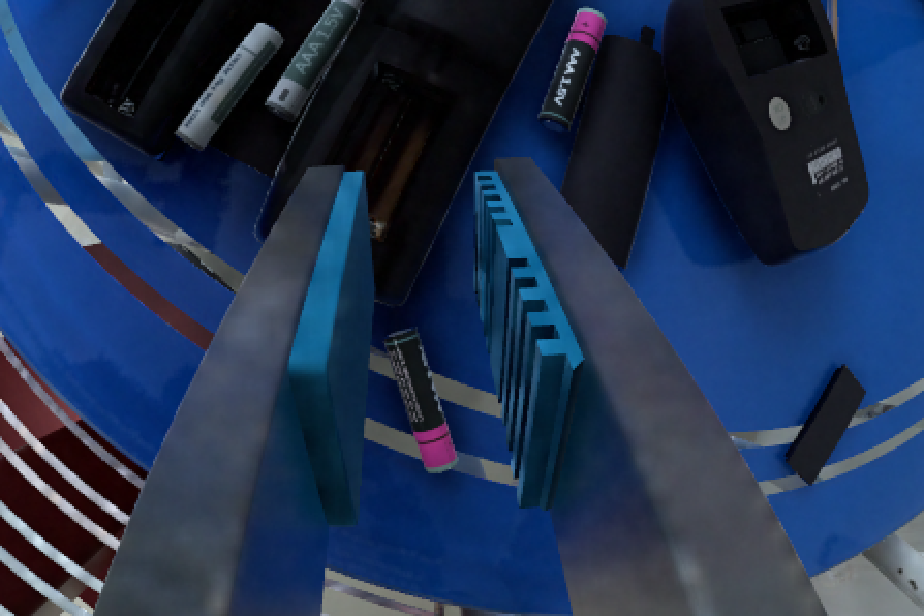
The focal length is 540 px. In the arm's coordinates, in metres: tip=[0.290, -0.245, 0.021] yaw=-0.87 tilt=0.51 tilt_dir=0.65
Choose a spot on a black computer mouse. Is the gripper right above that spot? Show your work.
Black computer mouse: at (778, 42)
Going straight down, the gripper lands at: (412, 249)
Gap right in the image: about 0.125 m
Gap up in the image: about 0.067 m
Image right, in the arm's axes = (cos(yaw), sin(yaw)) = (cos(-0.87), sin(-0.87)) = (0.645, -0.764)
Image up, in the arm's axes = (-sin(yaw), cos(yaw)) = (0.764, 0.645)
Move = gap right * image right + gap up * image up = 0.125 * (0.645, -0.764) + 0.067 * (0.764, 0.645) = (0.132, -0.052) m
Target = tip + move = (0.290, -0.245) + (0.132, -0.052) = (0.422, -0.297) m
Length of the move = sqrt(0.132^2 + (-0.052)^2) = 0.142 m
Lined up (within 0.02 m)? 0.142 >= 0.02, so no
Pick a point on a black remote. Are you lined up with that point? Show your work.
Black remote: at (170, 65)
Going straight down, the gripper lands at: (412, 249)
Gap right in the image: about -0.071 m
Gap up in the image: about 0.061 m
Image right, in the arm's axes = (cos(yaw), sin(yaw)) = (cos(-0.87), sin(-0.87)) = (0.645, -0.764)
Image up, in the arm's axes = (-sin(yaw), cos(yaw)) = (0.764, 0.645)
Move = gap right * image right + gap up * image up = -0.071 * (0.645, -0.764) + 0.061 * (0.764, 0.645) = (0.001, 0.094) m
Target = tip + move = (0.290, -0.245) + (0.001, 0.094) = (0.291, -0.151) m
Length of the move = sqrt(0.001^2 + 0.094^2) = 0.094 m
Lined up (within 0.02 m)? 0.094 >= 0.02, so no
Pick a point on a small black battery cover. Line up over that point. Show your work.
Small black battery cover: at (836, 397)
Going straight down, the gripper lands at: (412, 249)
Gap right in the image: about 0.165 m
Gap up in the image: about -0.061 m
Image right, in the arm's axes = (cos(yaw), sin(yaw)) = (cos(-0.87), sin(-0.87)) = (0.645, -0.764)
Image up, in the arm's axes = (-sin(yaw), cos(yaw)) = (0.764, 0.645)
Move = gap right * image right + gap up * image up = 0.165 * (0.645, -0.764) + (-0.061) * (0.764, 0.645) = (0.060, -0.165) m
Target = tip + move = (0.290, -0.245) + (0.060, -0.165) = (0.350, -0.410) m
Length of the move = sqrt(0.060^2 + (-0.165)^2) = 0.176 m
Lined up to begin with (within 0.02 m)? 0.176 >= 0.02, so no
